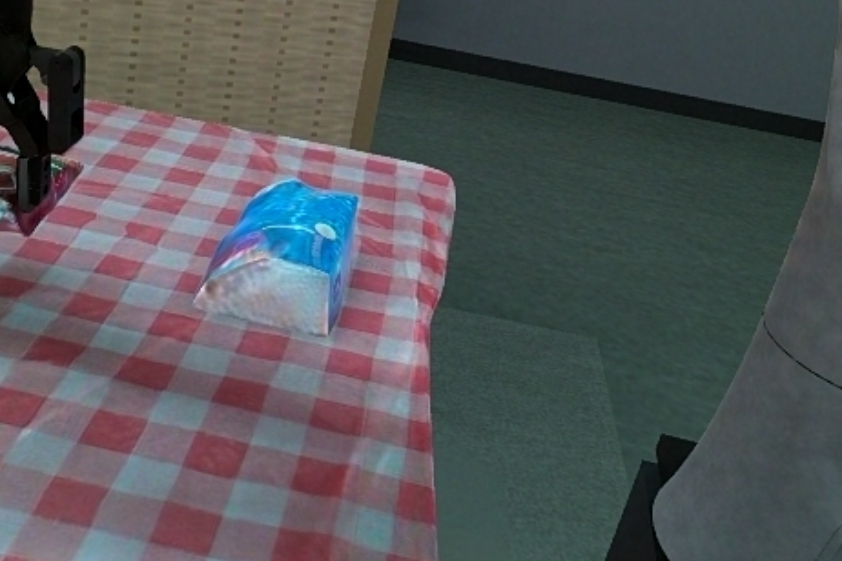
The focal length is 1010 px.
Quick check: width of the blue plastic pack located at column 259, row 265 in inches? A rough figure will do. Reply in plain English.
In reality, the blue plastic pack located at column 259, row 265 is 4in wide.
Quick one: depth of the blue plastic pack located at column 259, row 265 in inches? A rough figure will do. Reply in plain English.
In camera coordinates, the blue plastic pack located at column 259, row 265 has a depth of 28in.
